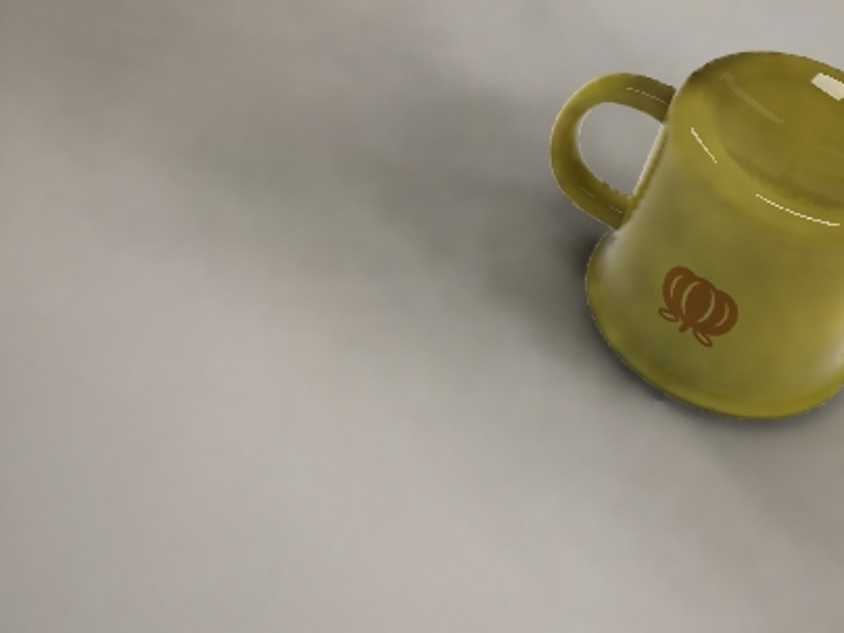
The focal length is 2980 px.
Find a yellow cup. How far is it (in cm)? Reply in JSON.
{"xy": [794, 163], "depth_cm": 95.2}
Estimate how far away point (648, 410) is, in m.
0.976
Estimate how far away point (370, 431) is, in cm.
93.1
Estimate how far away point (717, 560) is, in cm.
94.0
